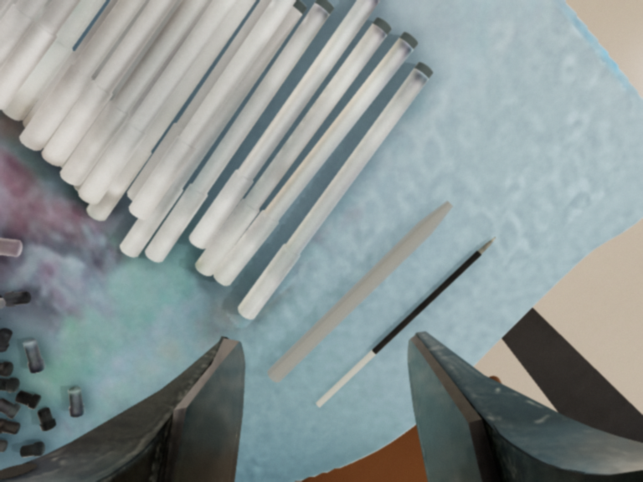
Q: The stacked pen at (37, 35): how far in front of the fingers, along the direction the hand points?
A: about 5.8 inches
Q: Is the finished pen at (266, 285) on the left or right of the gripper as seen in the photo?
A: left
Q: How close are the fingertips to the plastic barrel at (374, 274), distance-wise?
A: about 5.3 inches
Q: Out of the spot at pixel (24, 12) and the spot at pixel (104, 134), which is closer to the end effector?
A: the spot at pixel (104, 134)
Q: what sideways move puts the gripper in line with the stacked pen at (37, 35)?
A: 4.6 inches left
